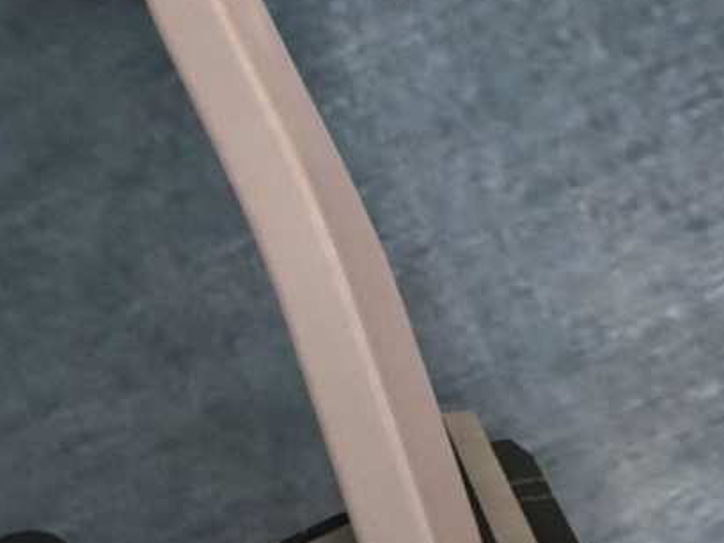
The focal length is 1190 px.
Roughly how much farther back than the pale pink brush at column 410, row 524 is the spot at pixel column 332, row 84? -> about 6.8 centimeters
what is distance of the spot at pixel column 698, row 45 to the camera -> about 19.4 centimeters
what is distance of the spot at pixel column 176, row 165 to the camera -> about 20.2 centimeters
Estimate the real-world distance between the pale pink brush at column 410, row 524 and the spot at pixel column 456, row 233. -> about 7.8 centimeters
